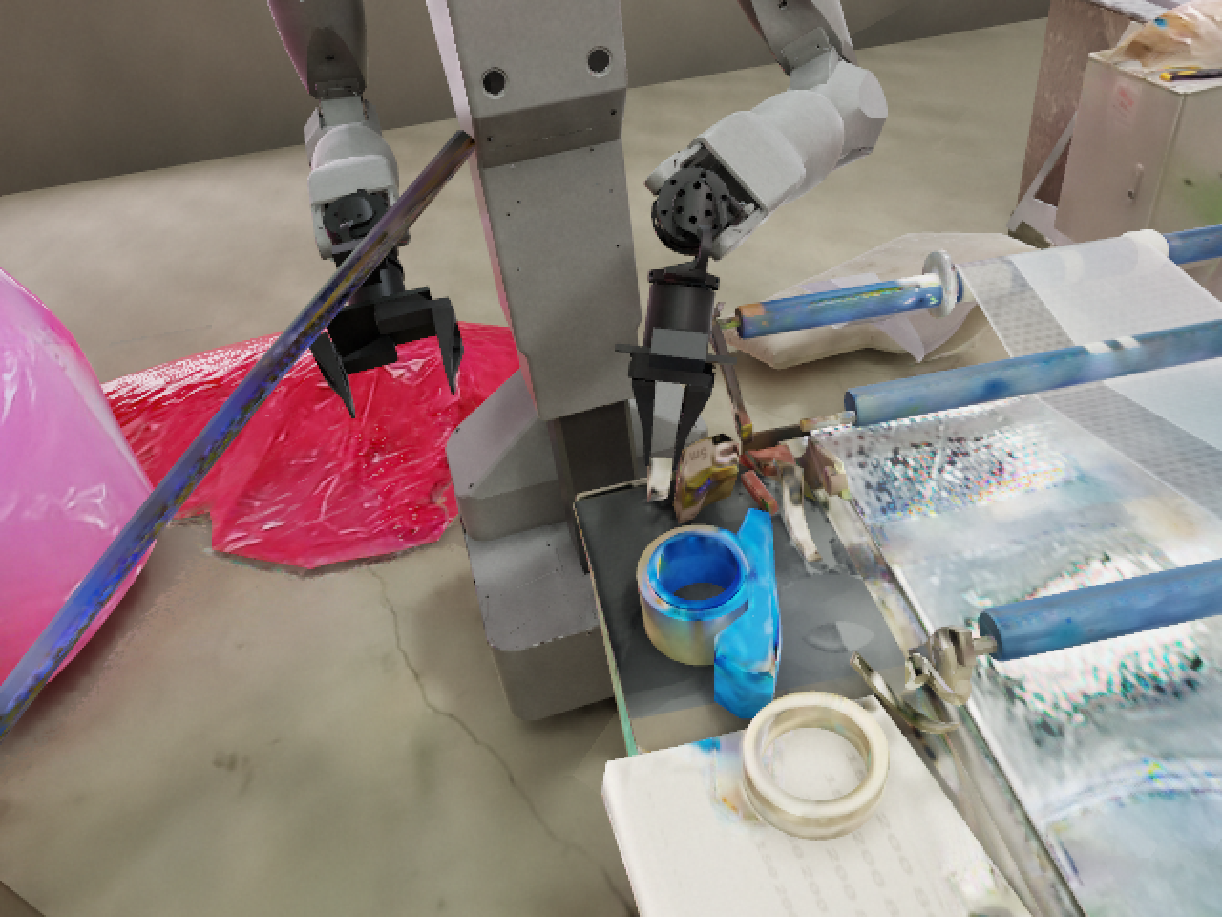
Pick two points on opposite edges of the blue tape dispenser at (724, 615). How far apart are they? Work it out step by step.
True span ≈ 11.3 cm
Edge pixels: (643, 623), (778, 610)
Apparent span = √((778 - 643)² + (623 - 610)²) = 136 px
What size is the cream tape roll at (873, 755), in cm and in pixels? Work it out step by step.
True span ≈ 10.2 cm
Edge pixels: (816, 691), (816, 840)
Apparent span = 840 - 691 = 149 px
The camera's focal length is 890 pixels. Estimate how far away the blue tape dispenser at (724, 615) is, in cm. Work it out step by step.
Distance from the camera = focal length × true span / apparent span = 890 × 11.3 / 136 = 73.9 cm
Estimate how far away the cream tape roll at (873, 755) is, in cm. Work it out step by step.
Distance from the camera = focal length × true span / apparent span = 890 × 10.2 / 149 = 60.9 cm
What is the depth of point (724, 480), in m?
0.847
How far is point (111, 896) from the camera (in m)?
1.451
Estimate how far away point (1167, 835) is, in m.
0.554
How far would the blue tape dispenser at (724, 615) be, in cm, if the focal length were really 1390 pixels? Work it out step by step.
Distance from the camera = focal length × true span / apparent span = 1390 × 11.3 / 136 = 115.5 cm
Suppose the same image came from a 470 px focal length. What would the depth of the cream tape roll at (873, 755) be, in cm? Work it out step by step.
Distance from the camera = focal length × true span / apparent span = 470 × 10.2 / 149 = 32.2 cm
